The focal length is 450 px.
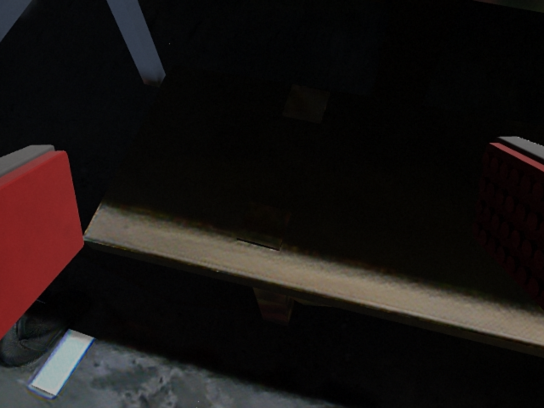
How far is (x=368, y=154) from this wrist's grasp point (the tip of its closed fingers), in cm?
43.3

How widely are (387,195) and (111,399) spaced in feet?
2.050

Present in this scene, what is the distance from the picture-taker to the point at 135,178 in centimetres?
53.4

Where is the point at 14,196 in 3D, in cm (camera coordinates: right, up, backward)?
(-4.1, 0.1, -7.4)

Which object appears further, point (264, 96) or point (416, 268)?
point (264, 96)

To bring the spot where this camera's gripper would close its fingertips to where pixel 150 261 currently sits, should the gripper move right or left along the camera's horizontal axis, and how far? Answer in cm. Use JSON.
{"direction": "left", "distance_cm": 13.6}

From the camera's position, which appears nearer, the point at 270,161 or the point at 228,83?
the point at 270,161

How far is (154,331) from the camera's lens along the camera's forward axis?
85.8 cm

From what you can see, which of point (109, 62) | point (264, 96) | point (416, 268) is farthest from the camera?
point (109, 62)

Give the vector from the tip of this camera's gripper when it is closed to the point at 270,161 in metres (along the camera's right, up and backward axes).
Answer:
(-0.002, 0.042, -0.421)

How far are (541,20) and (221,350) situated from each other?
1.112 metres

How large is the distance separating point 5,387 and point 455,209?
82.3 centimetres

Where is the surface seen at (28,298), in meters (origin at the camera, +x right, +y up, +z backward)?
(-0.041, -0.016, -0.078)

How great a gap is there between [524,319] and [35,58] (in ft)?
4.026

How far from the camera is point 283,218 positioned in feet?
1.608

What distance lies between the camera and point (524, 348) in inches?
16.86

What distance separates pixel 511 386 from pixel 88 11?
4.327 feet

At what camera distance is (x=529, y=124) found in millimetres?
525

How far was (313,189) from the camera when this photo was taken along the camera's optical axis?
0.510 meters

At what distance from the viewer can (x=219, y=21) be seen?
1203 millimetres

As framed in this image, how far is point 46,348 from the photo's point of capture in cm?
84.1

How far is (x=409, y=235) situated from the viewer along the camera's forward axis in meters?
0.476

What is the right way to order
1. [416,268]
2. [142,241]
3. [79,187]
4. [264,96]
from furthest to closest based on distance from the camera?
[79,187] → [264,96] → [142,241] → [416,268]

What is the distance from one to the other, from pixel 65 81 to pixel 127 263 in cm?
52.4

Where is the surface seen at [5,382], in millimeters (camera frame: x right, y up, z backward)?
(-479, -322, -832)

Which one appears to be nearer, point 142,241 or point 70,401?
point 142,241

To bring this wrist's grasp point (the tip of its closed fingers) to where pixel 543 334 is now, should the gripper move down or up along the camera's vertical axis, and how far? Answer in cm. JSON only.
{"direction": "down", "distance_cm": 13.0}
